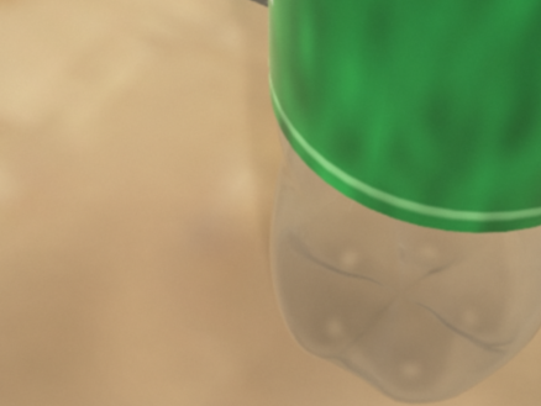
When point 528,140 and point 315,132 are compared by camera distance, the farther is point 315,132.
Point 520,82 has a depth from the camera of 142 mm.
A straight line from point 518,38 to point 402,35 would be 19 mm long.
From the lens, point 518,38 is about 134 mm away.
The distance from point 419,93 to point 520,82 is 18 mm.
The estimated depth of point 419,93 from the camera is 149 mm.
